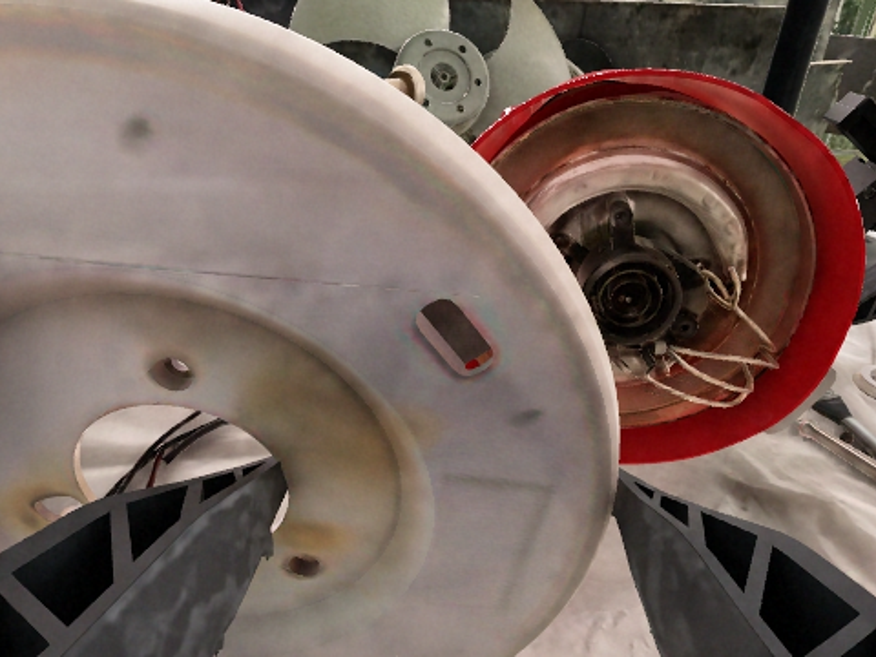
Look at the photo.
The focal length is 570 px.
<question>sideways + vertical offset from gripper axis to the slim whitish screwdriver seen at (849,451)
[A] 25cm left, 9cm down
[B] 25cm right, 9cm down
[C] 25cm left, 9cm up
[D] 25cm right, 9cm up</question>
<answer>[B]</answer>
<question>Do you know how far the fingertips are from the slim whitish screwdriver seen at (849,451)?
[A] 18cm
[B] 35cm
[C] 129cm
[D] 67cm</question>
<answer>[B]</answer>
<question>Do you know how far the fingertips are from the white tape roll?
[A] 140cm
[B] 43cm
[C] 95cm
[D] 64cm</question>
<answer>[B]</answer>
